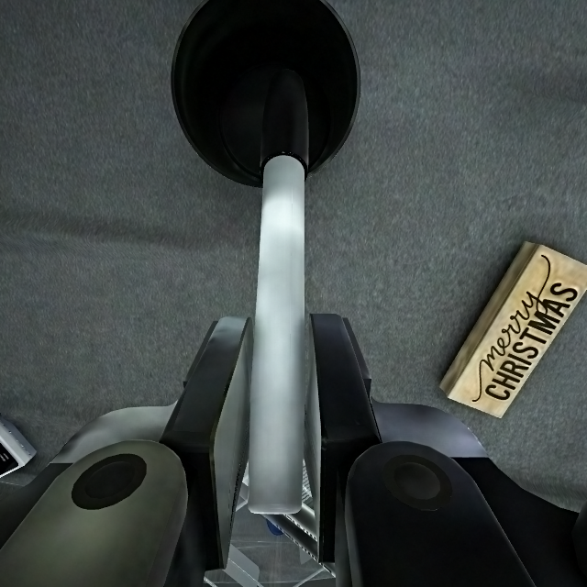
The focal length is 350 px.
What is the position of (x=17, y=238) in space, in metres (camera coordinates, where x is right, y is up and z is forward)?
(-0.207, 0.041, 0.262)

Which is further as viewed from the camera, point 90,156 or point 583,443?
point 583,443

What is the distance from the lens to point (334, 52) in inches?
6.63

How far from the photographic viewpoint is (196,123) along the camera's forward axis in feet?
0.58

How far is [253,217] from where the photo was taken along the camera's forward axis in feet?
0.89

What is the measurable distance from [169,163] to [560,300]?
12.18 inches

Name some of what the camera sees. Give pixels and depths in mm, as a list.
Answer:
- white marker [285,265]: 77 mm
- wooden block [512,350]: 272 mm

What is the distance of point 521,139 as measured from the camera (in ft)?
0.84

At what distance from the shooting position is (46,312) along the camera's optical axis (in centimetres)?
29.0

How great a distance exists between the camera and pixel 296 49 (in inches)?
7.67

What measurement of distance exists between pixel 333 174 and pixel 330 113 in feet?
0.16

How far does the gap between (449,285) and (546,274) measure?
0.07 m

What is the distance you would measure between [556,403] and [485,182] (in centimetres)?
21.1

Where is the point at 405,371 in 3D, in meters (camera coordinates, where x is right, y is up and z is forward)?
(0.098, -0.069, 0.306)

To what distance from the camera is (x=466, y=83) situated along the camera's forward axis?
0.24 meters

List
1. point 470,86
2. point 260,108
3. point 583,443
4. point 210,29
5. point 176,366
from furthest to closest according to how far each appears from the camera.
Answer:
point 583,443 → point 176,366 → point 470,86 → point 260,108 → point 210,29

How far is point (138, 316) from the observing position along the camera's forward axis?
0.29 m
